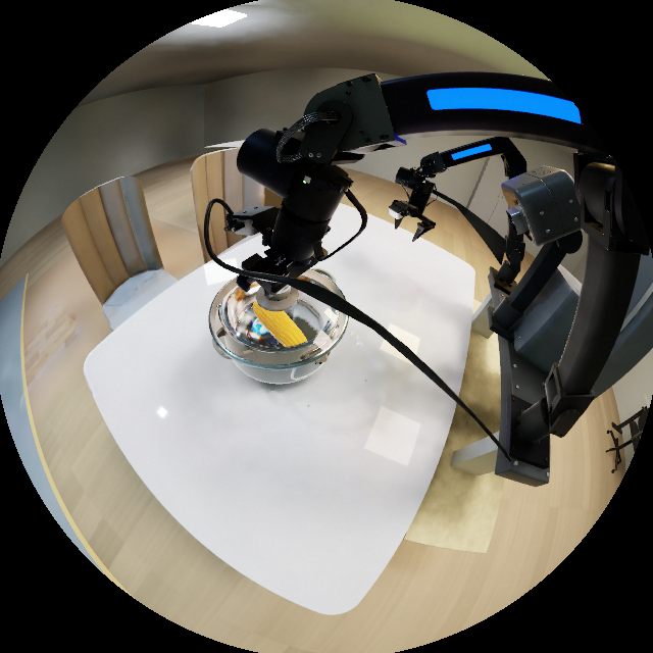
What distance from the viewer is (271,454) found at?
0.378 meters

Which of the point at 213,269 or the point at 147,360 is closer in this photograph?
the point at 147,360

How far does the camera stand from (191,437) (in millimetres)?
363

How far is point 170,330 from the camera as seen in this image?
0.509 meters

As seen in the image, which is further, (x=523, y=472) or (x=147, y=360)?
(x=147, y=360)

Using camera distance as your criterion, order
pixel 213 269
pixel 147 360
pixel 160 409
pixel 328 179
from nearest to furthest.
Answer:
pixel 328 179 → pixel 160 409 → pixel 147 360 → pixel 213 269

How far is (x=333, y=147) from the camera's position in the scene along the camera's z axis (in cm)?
13.8

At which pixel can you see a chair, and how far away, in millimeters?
[109, 249], 762 millimeters

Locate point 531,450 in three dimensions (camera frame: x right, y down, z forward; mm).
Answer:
(339, 205, 232)

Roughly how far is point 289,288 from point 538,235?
417mm

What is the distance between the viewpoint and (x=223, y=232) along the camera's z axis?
1184 millimetres

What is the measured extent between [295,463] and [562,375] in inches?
17.82

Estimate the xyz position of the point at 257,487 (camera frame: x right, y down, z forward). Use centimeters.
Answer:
(-12.5, 29.1, 33.2)

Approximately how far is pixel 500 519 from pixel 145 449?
1.822 metres

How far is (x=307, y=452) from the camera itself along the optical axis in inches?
15.42

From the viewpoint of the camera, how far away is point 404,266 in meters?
0.856

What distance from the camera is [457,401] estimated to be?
8.42 inches

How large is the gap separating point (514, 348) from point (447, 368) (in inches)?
8.12
